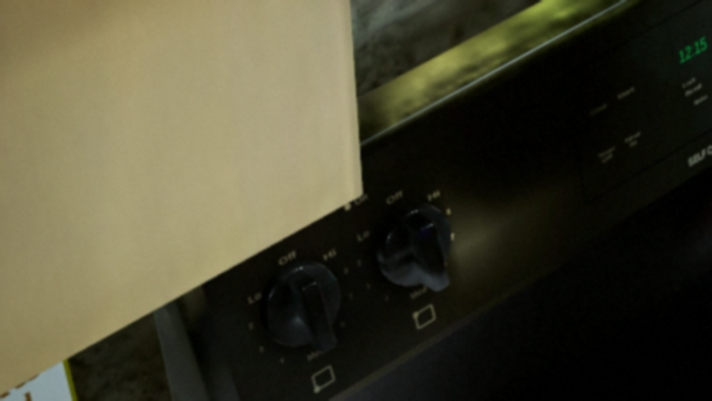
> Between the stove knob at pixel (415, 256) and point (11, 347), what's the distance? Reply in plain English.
Best guess: 47.3 centimeters.
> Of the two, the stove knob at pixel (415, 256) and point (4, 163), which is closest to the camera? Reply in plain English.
Point (4, 163) is nearer.
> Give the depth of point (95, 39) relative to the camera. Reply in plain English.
Close to 42.2 centimeters.
